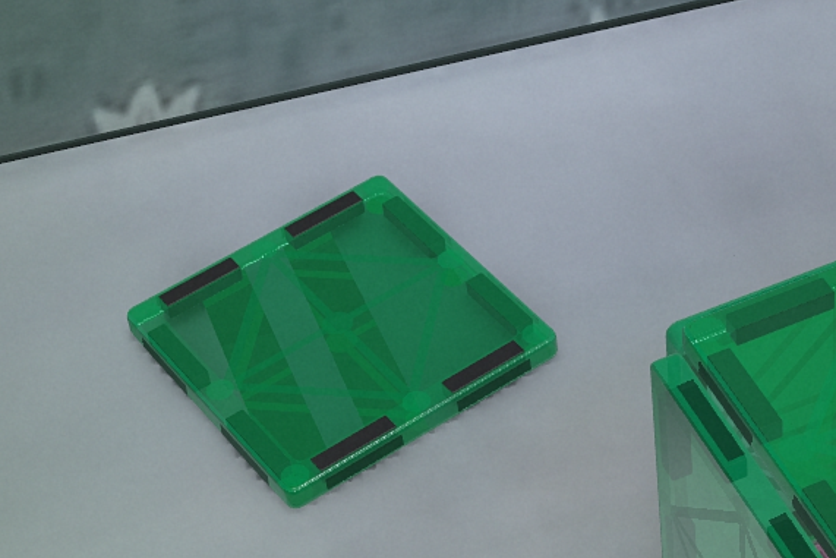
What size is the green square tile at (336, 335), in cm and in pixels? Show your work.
Physical size ≈ 7.5 cm
Opposite edges: (205, 414), (471, 256)
Size in pixels = √((471 − 205)² + (414 − 256)²) = 309 px
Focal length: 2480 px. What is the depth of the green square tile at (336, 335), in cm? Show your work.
Depth = focal length × physical size ÷ size in pixels = 2480 × 7.5 ÷ 309 = 60.2 cm
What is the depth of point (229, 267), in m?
0.594
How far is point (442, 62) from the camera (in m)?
0.652
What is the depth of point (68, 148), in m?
0.643
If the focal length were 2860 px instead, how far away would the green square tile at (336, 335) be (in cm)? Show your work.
Depth = focal length × physical size ÷ size in pixels = 2860 × 7.5 ÷ 309 = 69.4 cm
